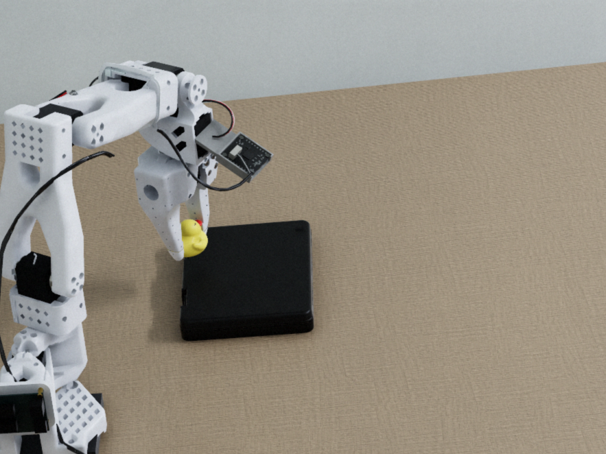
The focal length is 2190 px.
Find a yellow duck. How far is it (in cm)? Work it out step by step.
Position in the image: (190, 228)
Edge pixels: (193, 220), (194, 255)
Apparent span = sqrt((194 - 193)^2 + (255 - 220)^2) = 35 px
True span: about 3.0 cm
Depth = focal length * true span / apparent span = 2190 * 3.0 / 35 = 187.7 cm
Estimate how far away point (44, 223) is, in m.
1.66
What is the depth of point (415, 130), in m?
2.08
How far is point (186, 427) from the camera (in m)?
1.72
